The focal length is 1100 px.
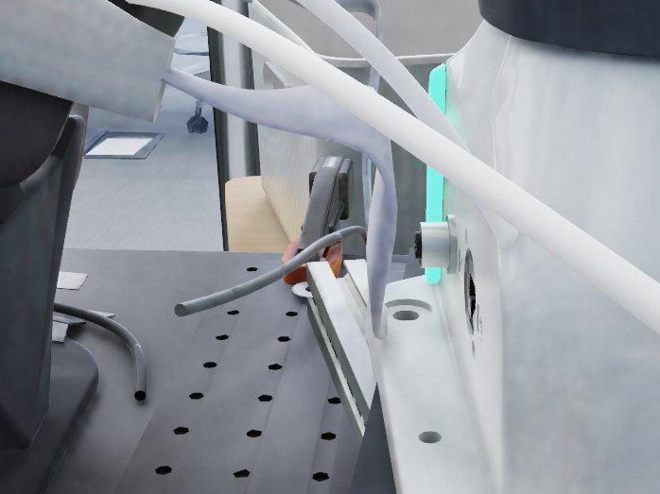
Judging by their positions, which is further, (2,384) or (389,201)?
(2,384)

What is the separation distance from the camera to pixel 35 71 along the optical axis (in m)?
0.253

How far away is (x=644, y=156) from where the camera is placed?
9.53 inches

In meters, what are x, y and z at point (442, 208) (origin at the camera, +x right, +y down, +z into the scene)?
(0.038, -0.013, 0.372)

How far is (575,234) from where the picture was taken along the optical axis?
133mm

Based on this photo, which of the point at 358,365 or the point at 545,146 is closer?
the point at 545,146

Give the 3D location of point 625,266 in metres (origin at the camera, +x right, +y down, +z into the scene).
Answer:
(0.034, 0.002, 0.128)

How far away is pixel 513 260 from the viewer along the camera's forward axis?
0.798ft

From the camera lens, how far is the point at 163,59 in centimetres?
25.2

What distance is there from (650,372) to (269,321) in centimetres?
25.8

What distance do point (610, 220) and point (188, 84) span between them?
3.92 inches

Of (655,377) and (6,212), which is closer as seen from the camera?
(655,377)

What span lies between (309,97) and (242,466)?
0.488ft

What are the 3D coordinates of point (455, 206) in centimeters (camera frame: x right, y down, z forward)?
(3.7, -1.2, 32.4)

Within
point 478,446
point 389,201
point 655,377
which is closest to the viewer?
point 655,377

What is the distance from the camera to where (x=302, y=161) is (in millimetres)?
681

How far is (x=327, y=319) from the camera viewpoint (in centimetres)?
41.5

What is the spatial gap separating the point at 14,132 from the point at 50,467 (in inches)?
5.66

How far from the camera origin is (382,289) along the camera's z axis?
0.267 m

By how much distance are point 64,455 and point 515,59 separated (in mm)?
215

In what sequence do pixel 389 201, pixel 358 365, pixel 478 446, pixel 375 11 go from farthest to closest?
pixel 375 11
pixel 358 365
pixel 478 446
pixel 389 201

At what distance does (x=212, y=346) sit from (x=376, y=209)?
0.623 ft

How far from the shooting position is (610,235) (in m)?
0.234
